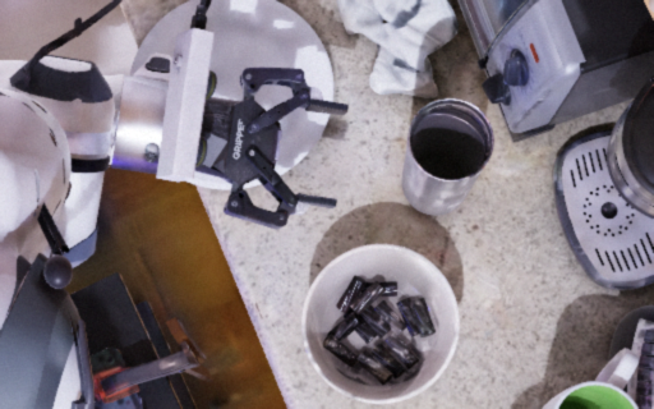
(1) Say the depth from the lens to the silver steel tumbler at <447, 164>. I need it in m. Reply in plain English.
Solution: Seen from the camera, the silver steel tumbler at <447, 164> lies at a depth of 1.36 m.
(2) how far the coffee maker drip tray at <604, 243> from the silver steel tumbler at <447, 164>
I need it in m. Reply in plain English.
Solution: The 3D distance between the coffee maker drip tray at <604, 243> and the silver steel tumbler at <447, 164> comes to 0.18 m.
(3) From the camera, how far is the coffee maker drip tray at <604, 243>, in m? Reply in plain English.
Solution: In camera coordinates, the coffee maker drip tray at <604, 243> has a depth of 1.34 m.
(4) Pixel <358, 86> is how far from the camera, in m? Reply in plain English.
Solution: From the viewpoint of this photo, pixel <358, 86> is 1.39 m away.
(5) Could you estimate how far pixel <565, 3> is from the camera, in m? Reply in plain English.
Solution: From where the picture was taken, pixel <565, 3> is about 1.19 m away.
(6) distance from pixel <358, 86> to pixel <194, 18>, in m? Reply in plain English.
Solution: The Euclidean distance from pixel <358, 86> to pixel <194, 18> measures 0.30 m.
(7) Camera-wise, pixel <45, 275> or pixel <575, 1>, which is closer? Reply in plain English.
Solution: Of pixel <45, 275> and pixel <575, 1>, the one in front from the camera's view is pixel <45, 275>.
